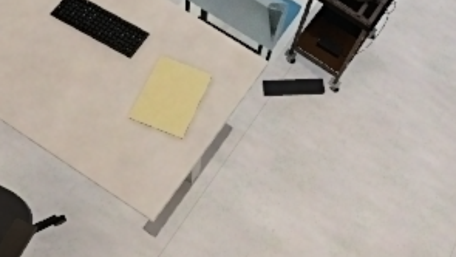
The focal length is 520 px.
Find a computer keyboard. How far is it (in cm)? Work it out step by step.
Position in the image: (88, 14)
Edge pixels: (60, 2), (140, 46)
Span in pixels = √((140 - 60)² + (46 - 2)²) = 91 px
Actual span ≈ 35.6 cm
Depth = focal length · actual span / span in pixels = 520 · 35.6 / 91 = 203.4 cm
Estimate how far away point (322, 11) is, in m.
2.843
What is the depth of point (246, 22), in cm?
236.0
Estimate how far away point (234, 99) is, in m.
1.970
